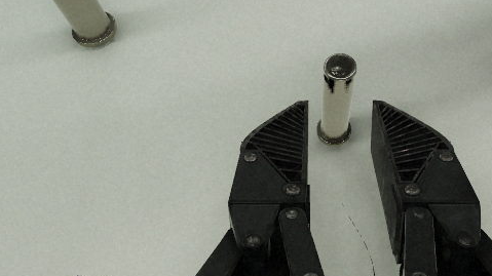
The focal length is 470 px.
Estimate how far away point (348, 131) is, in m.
0.242
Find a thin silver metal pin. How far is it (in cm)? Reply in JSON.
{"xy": [334, 90], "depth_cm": 19.5}
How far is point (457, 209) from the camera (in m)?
0.141
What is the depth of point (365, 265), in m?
0.213
